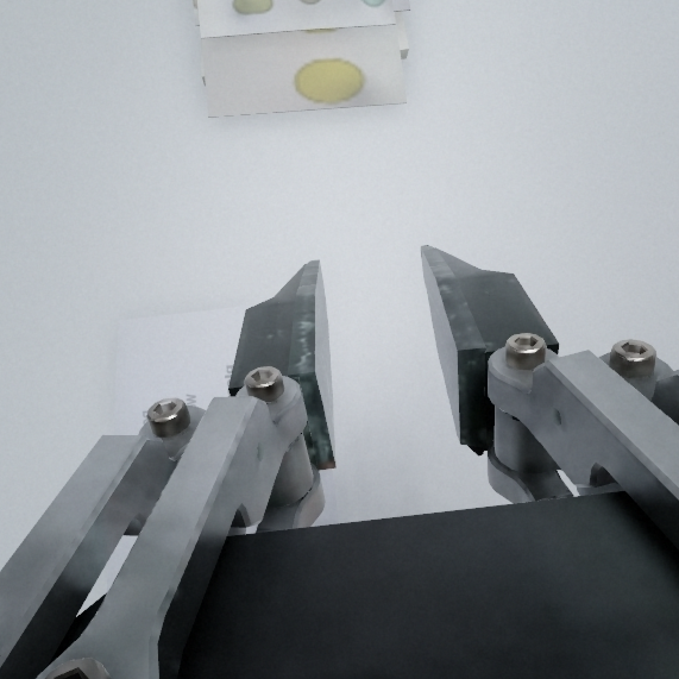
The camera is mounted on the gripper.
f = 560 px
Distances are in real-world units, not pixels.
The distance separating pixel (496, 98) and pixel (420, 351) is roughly 4.1 inches.
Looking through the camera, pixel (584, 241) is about 8.3 inches away.
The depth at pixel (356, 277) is 8.0 inches.
